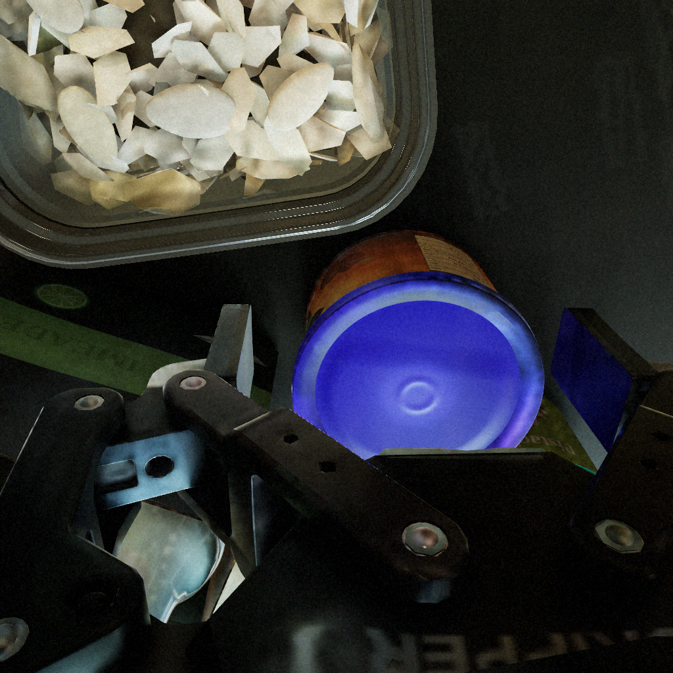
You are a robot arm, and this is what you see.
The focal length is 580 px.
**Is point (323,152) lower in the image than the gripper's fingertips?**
No.

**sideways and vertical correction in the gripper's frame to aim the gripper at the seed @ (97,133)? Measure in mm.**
Move the gripper 92 mm to the left and 47 mm up.

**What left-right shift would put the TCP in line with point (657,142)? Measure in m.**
Close to 0.111 m to the right.

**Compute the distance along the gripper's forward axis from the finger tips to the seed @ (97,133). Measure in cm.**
Approximately 4.0 cm.

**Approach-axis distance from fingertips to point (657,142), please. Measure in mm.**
Roughly 76 mm.

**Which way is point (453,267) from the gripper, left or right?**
Hmm, right.

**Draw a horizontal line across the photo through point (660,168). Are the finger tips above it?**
No.

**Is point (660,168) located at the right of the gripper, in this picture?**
yes

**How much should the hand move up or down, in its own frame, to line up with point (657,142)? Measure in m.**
The gripper's vertical error to point (657,142), expressed in its own frame, is 0.037 m up.

